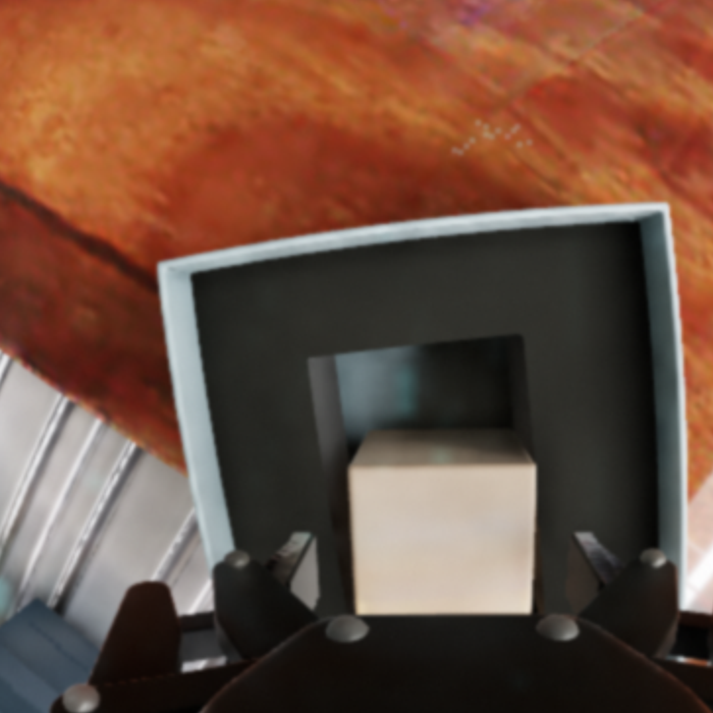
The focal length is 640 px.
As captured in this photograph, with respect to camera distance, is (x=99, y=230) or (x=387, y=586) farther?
(x=99, y=230)

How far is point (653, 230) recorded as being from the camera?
168 mm

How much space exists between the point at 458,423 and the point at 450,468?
0.194 ft

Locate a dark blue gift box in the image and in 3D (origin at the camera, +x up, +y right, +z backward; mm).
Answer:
[32,649], at (-126, -151, -242)

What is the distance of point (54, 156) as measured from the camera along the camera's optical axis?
0.842 feet

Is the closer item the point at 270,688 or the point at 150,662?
the point at 270,688

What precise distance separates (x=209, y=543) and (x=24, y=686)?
5.17 inches

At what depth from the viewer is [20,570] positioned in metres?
0.275

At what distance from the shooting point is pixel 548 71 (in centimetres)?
23.0

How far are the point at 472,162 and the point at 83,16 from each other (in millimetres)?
192

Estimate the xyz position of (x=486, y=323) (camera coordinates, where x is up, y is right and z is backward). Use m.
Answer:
(0.010, 0.038, -0.185)

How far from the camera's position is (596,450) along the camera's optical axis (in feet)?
0.603

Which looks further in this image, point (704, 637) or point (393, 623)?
point (704, 637)

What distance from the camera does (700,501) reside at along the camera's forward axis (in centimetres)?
23.3

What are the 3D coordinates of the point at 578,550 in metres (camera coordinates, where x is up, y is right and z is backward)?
(-0.052, 0.059, -0.158)

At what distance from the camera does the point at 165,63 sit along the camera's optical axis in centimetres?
24.8

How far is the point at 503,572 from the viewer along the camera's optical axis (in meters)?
0.183

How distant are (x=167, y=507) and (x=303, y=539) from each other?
11.1 cm
